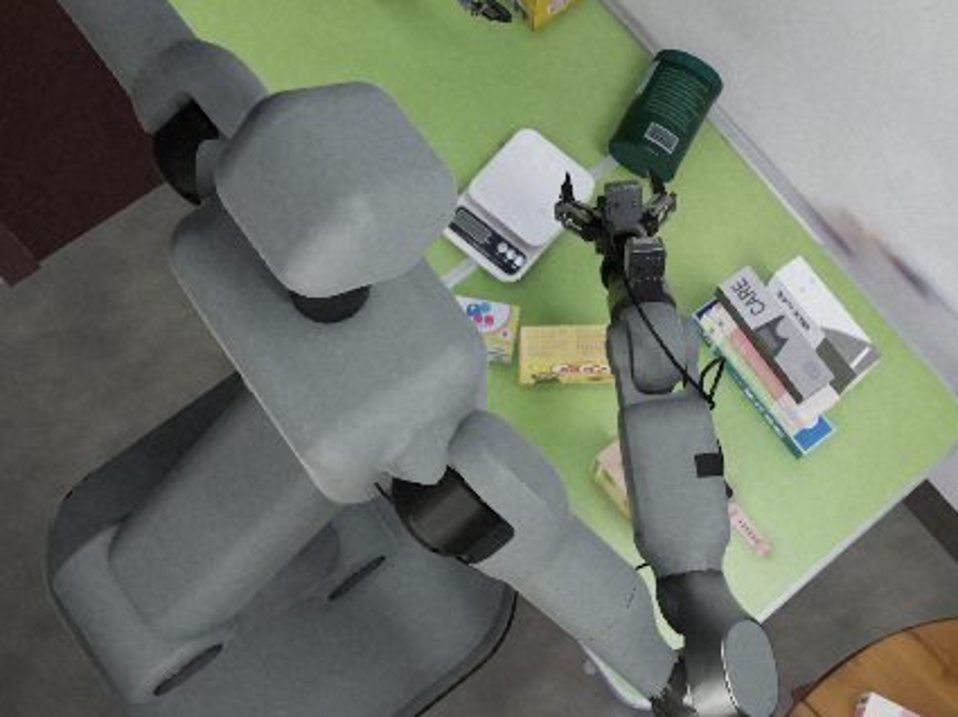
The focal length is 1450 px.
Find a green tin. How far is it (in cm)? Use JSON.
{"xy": [677, 118], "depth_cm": 194.8}
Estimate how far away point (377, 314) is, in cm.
130.4
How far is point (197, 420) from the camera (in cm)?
219.0
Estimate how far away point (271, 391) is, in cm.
129.1
